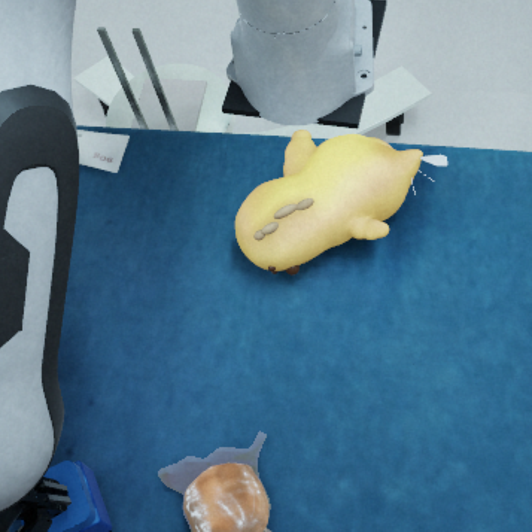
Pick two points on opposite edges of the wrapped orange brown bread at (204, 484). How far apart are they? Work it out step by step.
Physical size ≈ 9.0 cm
Edge pixels: (170, 487), (262, 481)
Apparent size = √((262 − 170)² + (487 − 481)²) = 92 px
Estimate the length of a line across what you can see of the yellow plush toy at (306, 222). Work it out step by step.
Physical size ≈ 18.1 cm
Edge pixels: (267, 269), (379, 138)
Apparent size = √((379 − 267)² + (269 − 138)²) = 172 px
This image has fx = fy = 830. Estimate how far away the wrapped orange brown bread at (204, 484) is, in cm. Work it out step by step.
Depth = focal length × physical size ÷ apparent size = 830 × 9.0 ÷ 92 = 81.2 cm
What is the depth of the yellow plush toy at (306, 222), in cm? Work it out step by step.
Depth = focal length × physical size ÷ apparent size = 830 × 18.1 ÷ 172 = 87.3 cm
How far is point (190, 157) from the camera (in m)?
1.000
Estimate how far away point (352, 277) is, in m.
0.899
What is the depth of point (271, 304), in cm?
89.3
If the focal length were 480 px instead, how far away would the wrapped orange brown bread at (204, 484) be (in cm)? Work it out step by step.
Depth = focal length × physical size ÷ apparent size = 480 × 9.0 ÷ 92 = 47.0 cm
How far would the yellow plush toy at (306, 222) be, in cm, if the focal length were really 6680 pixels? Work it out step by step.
Depth = focal length × physical size ÷ apparent size = 6680 × 18.1 ÷ 172 = 703.0 cm
